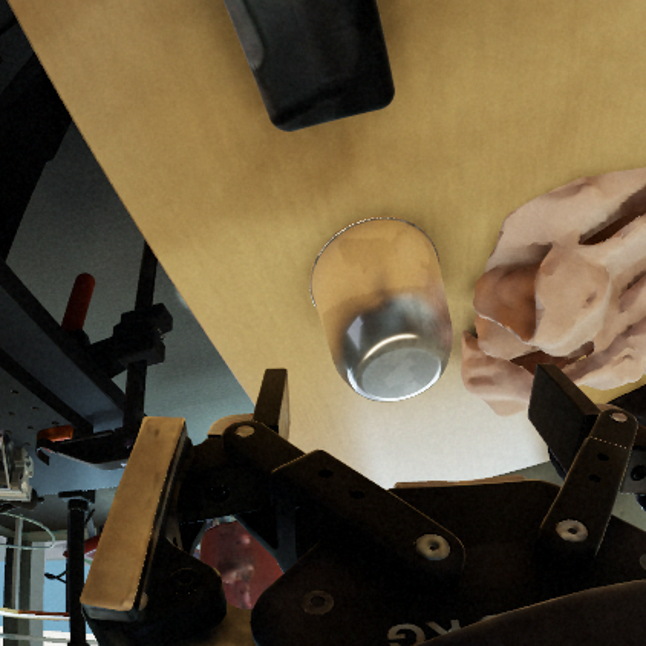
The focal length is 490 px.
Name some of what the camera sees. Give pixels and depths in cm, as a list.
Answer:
- shiny metal cup (389, 268): 21.9 cm
- long black box (294, 22): 12.4 cm

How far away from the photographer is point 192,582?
0.225 feet

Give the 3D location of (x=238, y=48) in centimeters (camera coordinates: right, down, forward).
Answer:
(-3.0, -9.9, 15.5)

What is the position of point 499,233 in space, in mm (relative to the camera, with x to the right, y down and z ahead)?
(96, -49, 249)

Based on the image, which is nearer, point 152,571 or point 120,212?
point 152,571

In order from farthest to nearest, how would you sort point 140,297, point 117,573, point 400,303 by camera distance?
1. point 140,297
2. point 400,303
3. point 117,573

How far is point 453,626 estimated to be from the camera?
62 mm

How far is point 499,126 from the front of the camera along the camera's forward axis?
0.196 meters

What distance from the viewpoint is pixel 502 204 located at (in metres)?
0.234

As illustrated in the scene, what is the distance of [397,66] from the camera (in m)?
0.169

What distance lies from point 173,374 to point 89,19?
1600 millimetres

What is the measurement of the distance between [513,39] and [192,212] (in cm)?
15.8

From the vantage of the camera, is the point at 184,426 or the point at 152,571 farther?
the point at 184,426

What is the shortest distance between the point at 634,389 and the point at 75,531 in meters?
0.652

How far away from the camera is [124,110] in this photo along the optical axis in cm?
16.6

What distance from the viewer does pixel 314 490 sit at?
0.087 meters

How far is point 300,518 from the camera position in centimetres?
9.5

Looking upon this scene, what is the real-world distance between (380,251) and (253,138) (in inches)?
3.06
